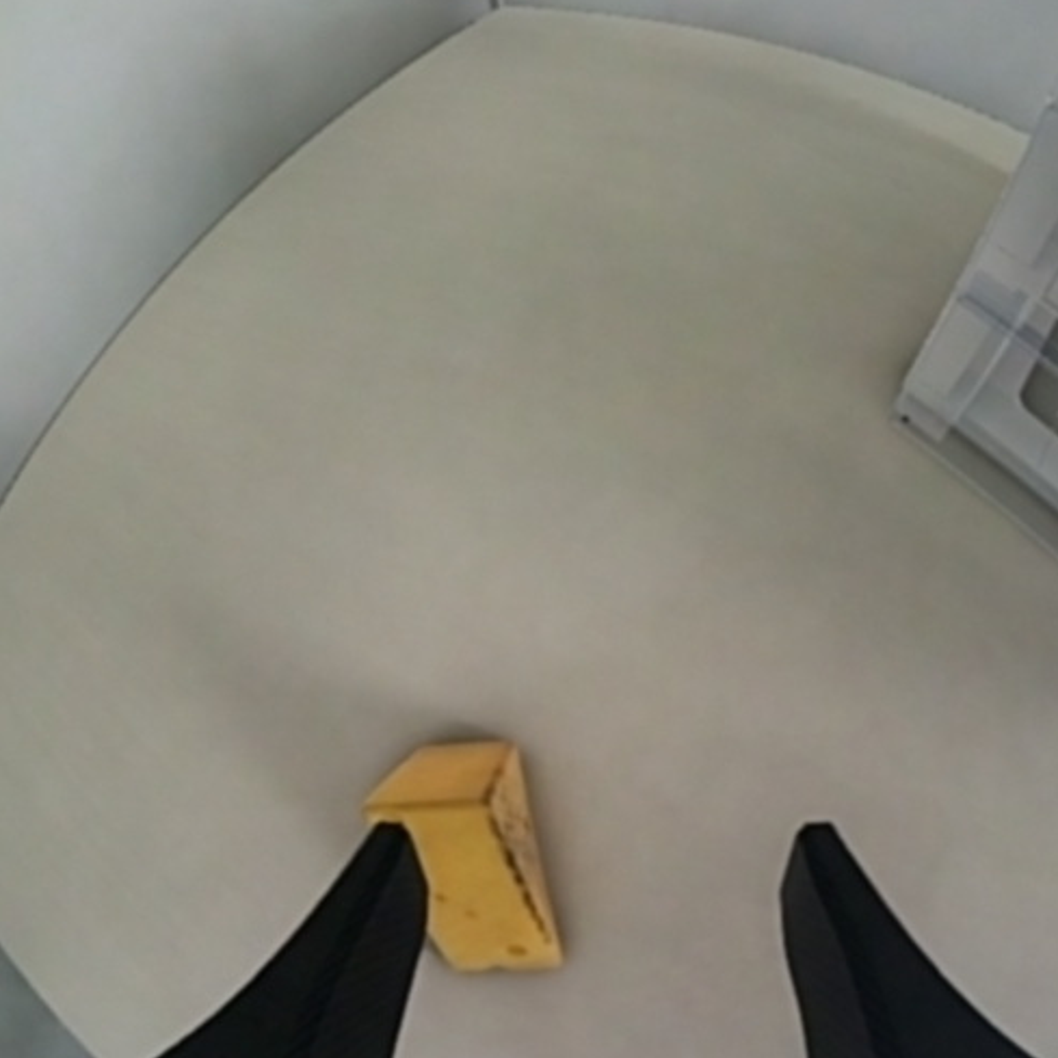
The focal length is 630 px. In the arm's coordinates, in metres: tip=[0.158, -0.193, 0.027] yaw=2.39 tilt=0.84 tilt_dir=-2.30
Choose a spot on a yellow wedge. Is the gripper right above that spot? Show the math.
Yellow wedge: at (483, 788)
Where the gripper would land: (615, 833)
Error right in the image ≈ -0.031 m
Error up in the image ≈ 0.012 m
Image right, in the arm's axes = (cos(yaw), sin(yaw)) = (cos(2.39), sin(2.39)) = (-0.731, 0.683)
Image up, in the arm's axes = (-sin(yaw), cos(yaw)) = (-0.683, -0.731)
Move = error right · image right + error up · image up = -0.031 · (-0.731, 0.683) + 0.012 · (-0.683, -0.731) = (0.014, -0.030) m
Target = tip + move = (0.158, -0.193) + (0.014, -0.030) = (0.172, -0.223) m
Length of the move = √(0.014² + (-0.030)²) = 0.033 m
Lined up (within 0.02 m)? 0.033 ≥ 0.02, so no
